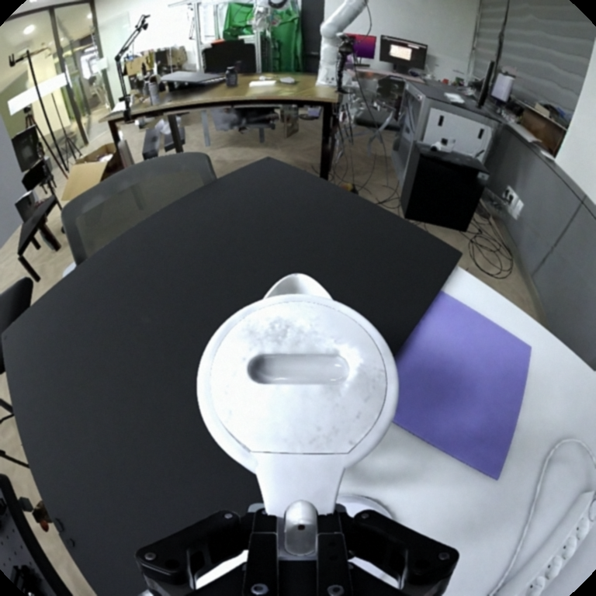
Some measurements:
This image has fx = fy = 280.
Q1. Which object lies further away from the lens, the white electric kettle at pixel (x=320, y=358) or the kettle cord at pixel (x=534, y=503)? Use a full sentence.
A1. Comparing the kettle cord at pixel (x=534, y=503) and the white electric kettle at pixel (x=320, y=358), the more distant object is the kettle cord.

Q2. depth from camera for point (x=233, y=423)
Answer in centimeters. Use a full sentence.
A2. Relative to the camera, point (x=233, y=423) sits at a depth of 13.6 cm.

